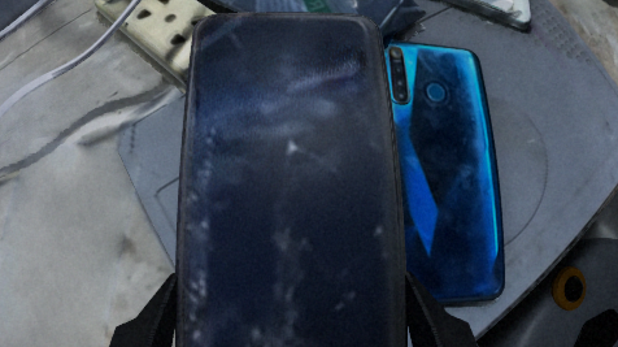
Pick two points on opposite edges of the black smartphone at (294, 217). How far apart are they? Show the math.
True span ≈ 8.6 cm
Edge pixels: (176, 217), (403, 217)
Span in the image = 403 - 176 = 227 px
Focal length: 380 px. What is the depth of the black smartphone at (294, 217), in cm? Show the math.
Distance = focal length · true span / span in the image = 380 · 8.6 / 227 = 14.4 cm
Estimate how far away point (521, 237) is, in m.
0.199
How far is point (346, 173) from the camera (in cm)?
14.5
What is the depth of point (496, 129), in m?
0.219
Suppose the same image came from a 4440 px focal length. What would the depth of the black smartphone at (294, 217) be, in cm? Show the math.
Distance = focal length · true span / span in the image = 4440 · 8.6 / 227 = 168.2 cm
